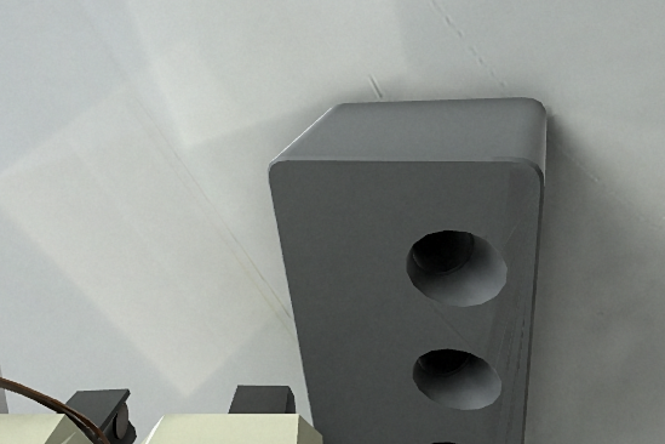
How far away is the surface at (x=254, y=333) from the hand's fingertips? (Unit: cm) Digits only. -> 5
